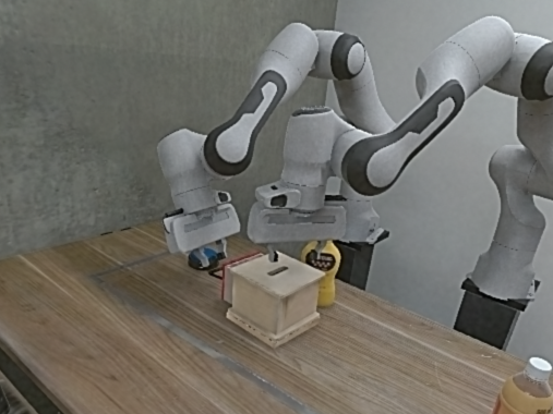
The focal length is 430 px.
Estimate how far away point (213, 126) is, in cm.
152.2
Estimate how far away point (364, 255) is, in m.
1.489
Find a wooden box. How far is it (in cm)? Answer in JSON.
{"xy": [283, 297], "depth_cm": 84.8}
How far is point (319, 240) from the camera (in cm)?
87.4
